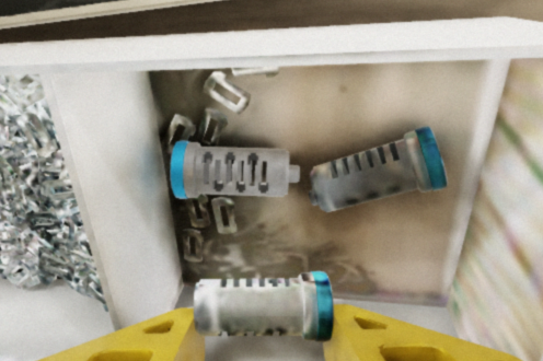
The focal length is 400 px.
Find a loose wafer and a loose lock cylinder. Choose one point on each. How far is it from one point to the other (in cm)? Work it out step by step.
Loose wafer: at (218, 74), depth ≈ 9.9 cm
Loose lock cylinder: at (288, 307), depth ≈ 8.4 cm
Difference in the image plane ≈ 5.6 cm
Depth difference = 9.9 - 8.4 = 1.5 cm
Distance = √(difference in the image plane² + depth difference²) = √(5.6² + 1.5²) = 5.8 cm
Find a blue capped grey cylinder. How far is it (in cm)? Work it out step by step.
Position in the image: (197, 176)
Edges: (169, 169), (299, 169)
Apparent size = 299 - 169 = 130 px
Physical size ≈ 3.2 cm
Distance = focal length · physical size / apparent size = 400 · 3.2 / 130 = 9.8 cm
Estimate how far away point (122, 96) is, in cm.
9.0
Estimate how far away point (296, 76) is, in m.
0.098
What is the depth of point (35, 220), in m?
0.130
